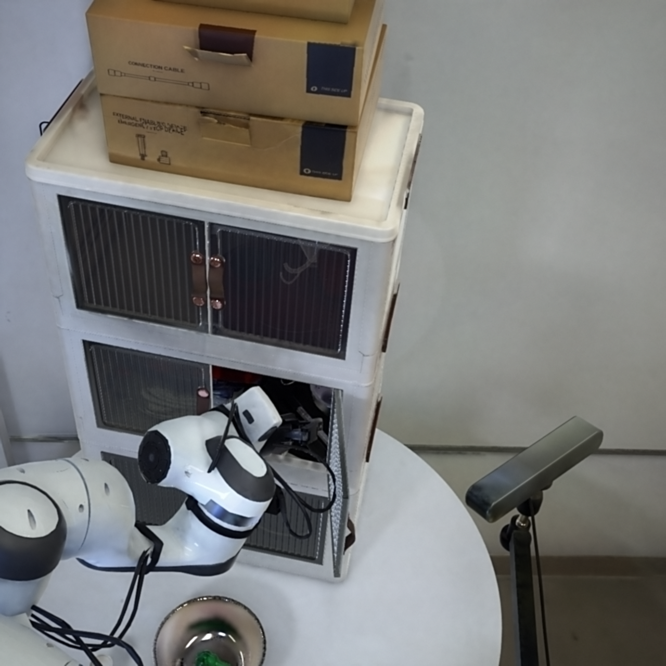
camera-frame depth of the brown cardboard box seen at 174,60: 1.09 m
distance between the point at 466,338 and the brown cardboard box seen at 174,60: 1.00 m
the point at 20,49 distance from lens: 1.45 m
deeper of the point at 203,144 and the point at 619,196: the point at 619,196
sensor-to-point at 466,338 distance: 1.93 m
